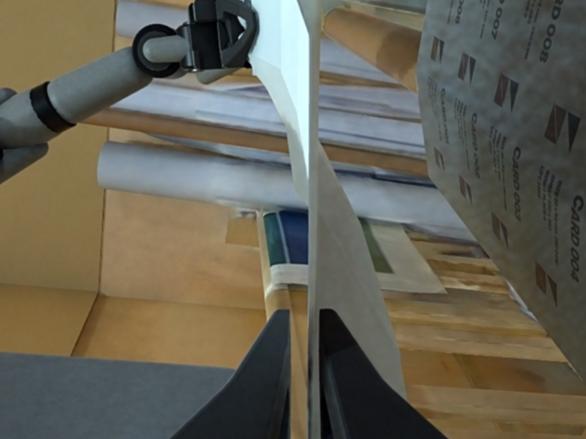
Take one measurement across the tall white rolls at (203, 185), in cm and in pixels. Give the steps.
Physical size ≈ 15.1 cm
Opposite edges: (201, 202), (207, 155)
Size in pixels = sqrt((207 - 201)^2 + (202 - 155)^2) = 47 px
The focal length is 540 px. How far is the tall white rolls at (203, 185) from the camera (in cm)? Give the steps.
Distance from the camera = focal length * physical size / size in pixels = 540 * 15.1 / 47 = 173.5 cm
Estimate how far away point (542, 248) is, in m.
0.276
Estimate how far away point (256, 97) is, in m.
1.721
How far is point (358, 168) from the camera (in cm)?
180.2
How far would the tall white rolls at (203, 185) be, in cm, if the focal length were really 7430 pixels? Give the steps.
Distance from the camera = focal length * physical size / size in pixels = 7430 * 15.1 / 47 = 2387.1 cm
